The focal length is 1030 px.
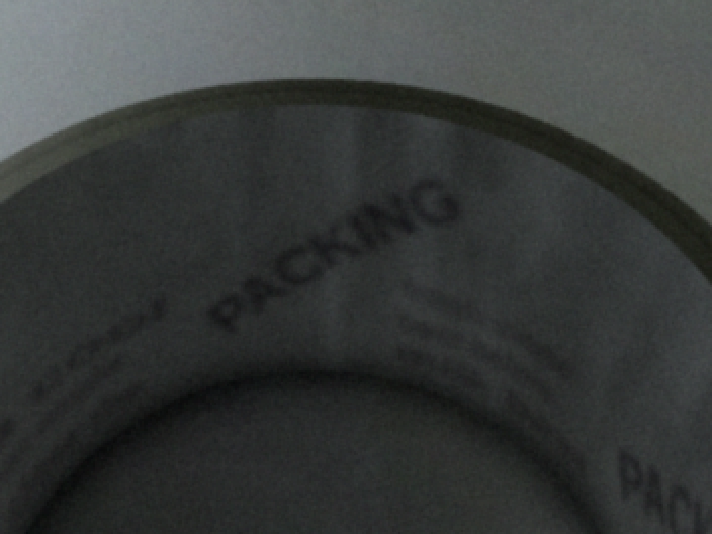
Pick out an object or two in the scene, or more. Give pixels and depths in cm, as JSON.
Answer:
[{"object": "tape roll", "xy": [205, 257], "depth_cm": 12.6}]

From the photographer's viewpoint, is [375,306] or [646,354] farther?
[375,306]

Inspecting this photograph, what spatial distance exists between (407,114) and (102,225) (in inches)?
1.41

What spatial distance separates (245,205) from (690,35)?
0.125 metres

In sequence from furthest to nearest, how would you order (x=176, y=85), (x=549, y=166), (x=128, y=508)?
(x=176, y=85)
(x=128, y=508)
(x=549, y=166)

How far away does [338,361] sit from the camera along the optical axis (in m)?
0.144

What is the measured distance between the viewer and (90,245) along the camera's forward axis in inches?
4.47

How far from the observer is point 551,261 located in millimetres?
116

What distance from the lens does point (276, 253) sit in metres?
0.128

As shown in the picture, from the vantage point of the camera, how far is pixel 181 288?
12.7 centimetres

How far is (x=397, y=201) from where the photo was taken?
121mm

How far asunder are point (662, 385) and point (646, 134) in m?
0.089

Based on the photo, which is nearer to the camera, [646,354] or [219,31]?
[646,354]

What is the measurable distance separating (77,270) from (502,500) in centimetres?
6.1

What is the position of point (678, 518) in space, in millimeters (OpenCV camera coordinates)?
(34, 26, 108)

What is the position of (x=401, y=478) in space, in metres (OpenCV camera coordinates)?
(0.006, 0.028, 0.134)

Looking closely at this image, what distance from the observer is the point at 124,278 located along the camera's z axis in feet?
0.396

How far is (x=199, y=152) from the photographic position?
0.373 feet
